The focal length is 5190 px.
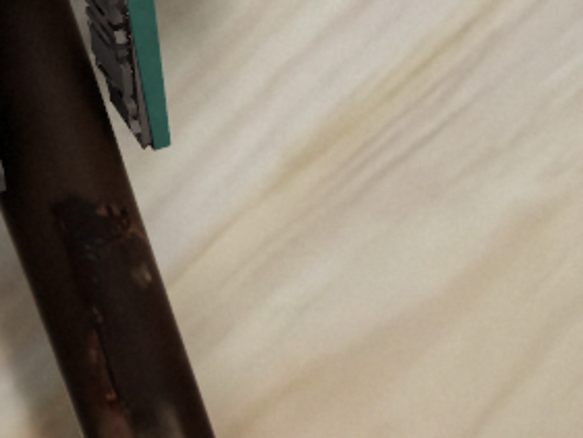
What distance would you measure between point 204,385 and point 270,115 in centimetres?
6.6

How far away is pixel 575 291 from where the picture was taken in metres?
1.173

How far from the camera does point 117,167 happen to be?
1.141 m

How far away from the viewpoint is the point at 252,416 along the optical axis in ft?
3.808

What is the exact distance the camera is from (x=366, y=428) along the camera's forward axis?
1161 millimetres

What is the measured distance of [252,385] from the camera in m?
1.163

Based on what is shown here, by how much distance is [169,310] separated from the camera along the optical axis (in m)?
1.136

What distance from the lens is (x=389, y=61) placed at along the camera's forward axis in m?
1.190

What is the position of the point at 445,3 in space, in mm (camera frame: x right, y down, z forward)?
(35, -50, 1195)

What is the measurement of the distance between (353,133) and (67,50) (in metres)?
0.077

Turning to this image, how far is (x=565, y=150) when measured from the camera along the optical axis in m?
1.184

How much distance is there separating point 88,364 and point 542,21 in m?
0.144

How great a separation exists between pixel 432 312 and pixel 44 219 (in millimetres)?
96

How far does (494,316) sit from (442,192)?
3.2 cm

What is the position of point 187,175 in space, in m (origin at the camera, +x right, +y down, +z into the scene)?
(-0.024, -0.010, 1.179)

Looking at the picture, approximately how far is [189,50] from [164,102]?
58 millimetres

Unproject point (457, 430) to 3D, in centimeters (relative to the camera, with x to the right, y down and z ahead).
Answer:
(3.7, 4.7, 116.2)

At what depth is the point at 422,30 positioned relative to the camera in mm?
1193
